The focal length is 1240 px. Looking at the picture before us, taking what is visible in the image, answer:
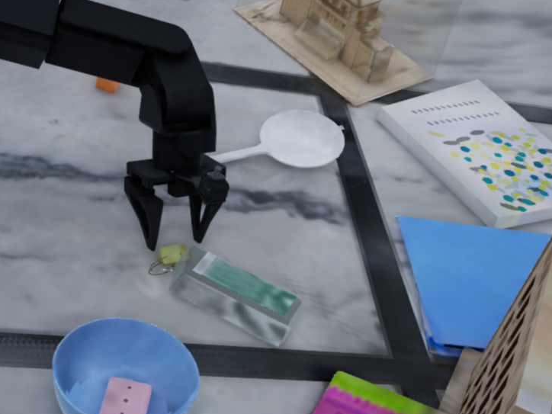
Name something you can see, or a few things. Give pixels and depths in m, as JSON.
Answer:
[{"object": "white round utensil", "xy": [309, 148], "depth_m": 1.726}, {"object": "white book", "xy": [527, 187], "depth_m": 1.757}, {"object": "clear rectangular container", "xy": [216, 281], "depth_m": 1.410}]

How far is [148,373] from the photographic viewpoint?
4.330ft

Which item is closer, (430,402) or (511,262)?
(430,402)

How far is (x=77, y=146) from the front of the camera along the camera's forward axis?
5.299 feet

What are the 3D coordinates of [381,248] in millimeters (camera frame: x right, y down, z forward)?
(137, 54, 1609)

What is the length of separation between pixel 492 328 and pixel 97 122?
0.587m

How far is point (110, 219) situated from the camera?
59.95 inches

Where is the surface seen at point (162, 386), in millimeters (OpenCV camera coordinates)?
(-120, 190, 1312)

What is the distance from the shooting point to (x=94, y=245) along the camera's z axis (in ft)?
4.857

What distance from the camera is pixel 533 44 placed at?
6.998 feet

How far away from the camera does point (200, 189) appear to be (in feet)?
4.541

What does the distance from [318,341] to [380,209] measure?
0.285 m

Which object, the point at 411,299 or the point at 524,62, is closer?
the point at 411,299

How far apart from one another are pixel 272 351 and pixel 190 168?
23.1 cm

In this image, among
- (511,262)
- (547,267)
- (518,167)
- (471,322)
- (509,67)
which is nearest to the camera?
(547,267)

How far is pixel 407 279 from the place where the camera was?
61.98 inches

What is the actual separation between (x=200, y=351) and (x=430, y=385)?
271 mm

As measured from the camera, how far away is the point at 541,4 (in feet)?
7.410
